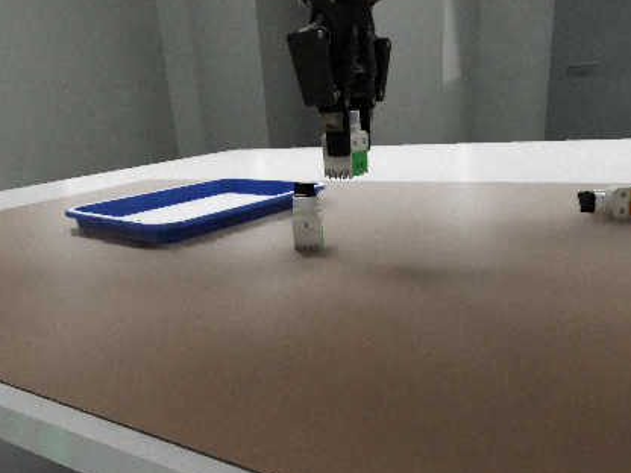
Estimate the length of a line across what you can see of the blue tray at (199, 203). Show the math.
Real size ≈ 34.0 cm
Edge pixels: (95, 230), (325, 185)
Apparent size = √((325 - 95)² + (230 - 185)²) = 234 px
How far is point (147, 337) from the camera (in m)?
0.35
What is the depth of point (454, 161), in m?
1.21
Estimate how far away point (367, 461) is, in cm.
21.6
